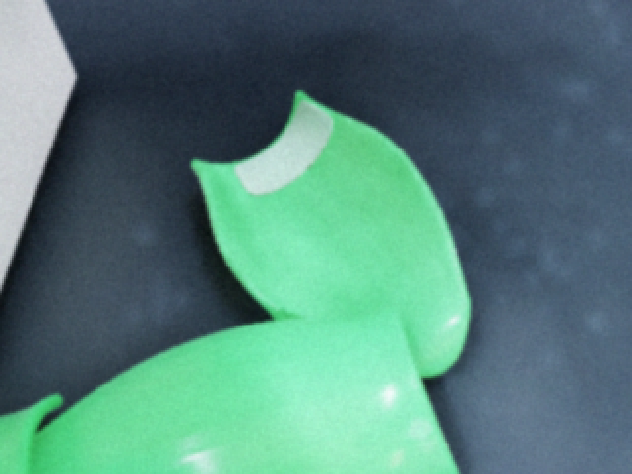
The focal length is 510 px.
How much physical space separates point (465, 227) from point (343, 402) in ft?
0.15

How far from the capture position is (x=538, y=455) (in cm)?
6.6

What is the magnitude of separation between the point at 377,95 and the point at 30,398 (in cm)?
9.1

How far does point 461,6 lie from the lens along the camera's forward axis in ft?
0.49

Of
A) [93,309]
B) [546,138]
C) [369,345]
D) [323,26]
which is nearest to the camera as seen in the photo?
[369,345]

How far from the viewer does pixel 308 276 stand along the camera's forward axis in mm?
85

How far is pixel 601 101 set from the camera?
4.62 inches

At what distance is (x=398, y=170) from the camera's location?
0.09 metres

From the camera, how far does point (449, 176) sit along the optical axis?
0.10m

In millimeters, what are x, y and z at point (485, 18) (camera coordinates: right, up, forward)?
(49, 62, 145)

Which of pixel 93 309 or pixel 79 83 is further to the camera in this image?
pixel 79 83

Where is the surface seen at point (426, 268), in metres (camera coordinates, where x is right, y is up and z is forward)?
(0.017, -0.005, 0.078)

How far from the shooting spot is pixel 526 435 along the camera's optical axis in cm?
6.8

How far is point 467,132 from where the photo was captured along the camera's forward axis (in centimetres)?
11.2

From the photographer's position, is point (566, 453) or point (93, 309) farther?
point (93, 309)

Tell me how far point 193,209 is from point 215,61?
2.02 inches
